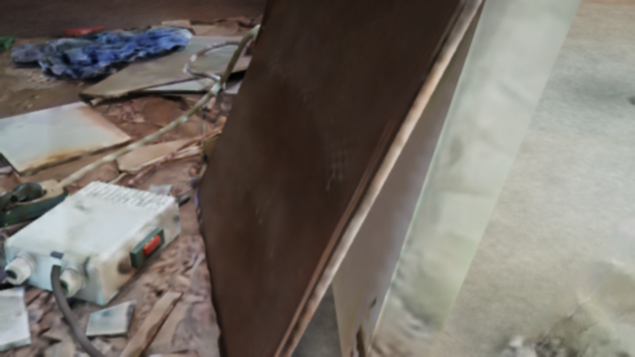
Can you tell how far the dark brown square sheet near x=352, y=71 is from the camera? 484 mm
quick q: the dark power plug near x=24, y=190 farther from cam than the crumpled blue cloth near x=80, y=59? No
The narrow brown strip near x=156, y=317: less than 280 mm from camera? No
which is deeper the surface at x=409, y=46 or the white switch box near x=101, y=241 The white switch box near x=101, y=241
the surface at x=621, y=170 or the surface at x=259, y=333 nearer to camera The surface at x=259, y=333
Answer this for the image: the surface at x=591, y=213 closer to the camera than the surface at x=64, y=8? Yes
